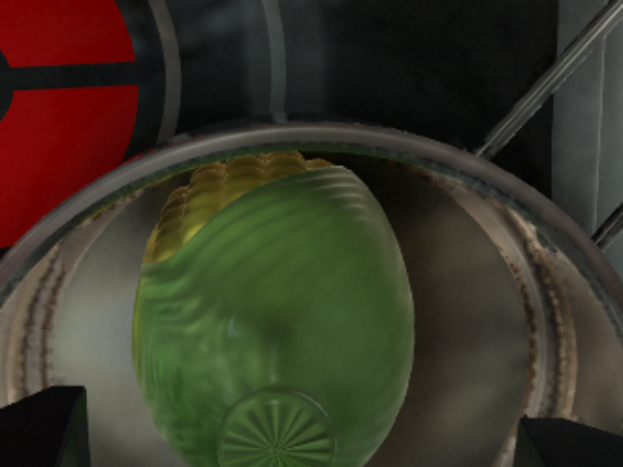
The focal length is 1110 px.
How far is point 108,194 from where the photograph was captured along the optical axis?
0.426 ft

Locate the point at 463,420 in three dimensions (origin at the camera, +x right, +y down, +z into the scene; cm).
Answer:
(2.4, 3.0, 17.8)

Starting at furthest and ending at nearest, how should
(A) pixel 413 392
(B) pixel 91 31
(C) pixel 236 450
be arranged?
(A) pixel 413 392 > (B) pixel 91 31 > (C) pixel 236 450

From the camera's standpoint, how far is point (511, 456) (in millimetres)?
180

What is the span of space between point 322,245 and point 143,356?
0.025 metres

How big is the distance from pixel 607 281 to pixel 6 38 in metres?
0.086

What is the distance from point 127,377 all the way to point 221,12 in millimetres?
59

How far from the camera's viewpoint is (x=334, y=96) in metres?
0.156

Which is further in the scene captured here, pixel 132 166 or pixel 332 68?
pixel 332 68

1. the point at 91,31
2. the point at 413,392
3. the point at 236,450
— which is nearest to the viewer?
the point at 236,450

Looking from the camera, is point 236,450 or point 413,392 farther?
point 413,392

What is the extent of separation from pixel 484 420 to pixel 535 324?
1.9 cm

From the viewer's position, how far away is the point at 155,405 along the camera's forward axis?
128 millimetres

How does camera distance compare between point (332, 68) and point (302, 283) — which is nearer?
point (302, 283)

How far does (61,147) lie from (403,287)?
0.178ft

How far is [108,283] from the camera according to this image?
16.5 centimetres

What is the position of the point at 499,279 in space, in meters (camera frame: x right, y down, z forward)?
(0.028, 0.007, 0.168)

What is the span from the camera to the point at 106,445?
17.6 centimetres

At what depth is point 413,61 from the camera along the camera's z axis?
0.508 ft

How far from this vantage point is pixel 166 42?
0.152 metres

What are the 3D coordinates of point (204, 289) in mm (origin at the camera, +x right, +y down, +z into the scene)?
(-12, 6, 125)

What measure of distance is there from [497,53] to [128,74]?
52mm

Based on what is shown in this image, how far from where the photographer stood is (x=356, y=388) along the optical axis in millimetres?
123
